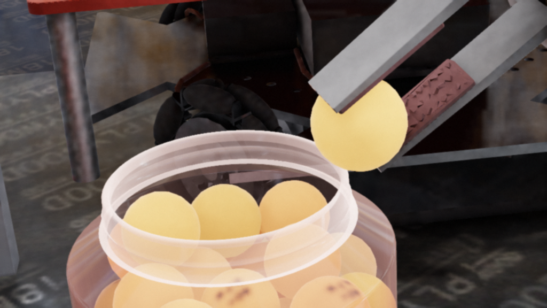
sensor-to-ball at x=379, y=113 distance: 385 millimeters
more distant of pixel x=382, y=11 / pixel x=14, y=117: pixel x=14, y=117
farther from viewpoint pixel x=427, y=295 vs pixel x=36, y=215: pixel x=36, y=215
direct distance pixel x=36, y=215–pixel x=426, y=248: 367 millimeters
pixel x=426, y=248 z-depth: 822 millimeters
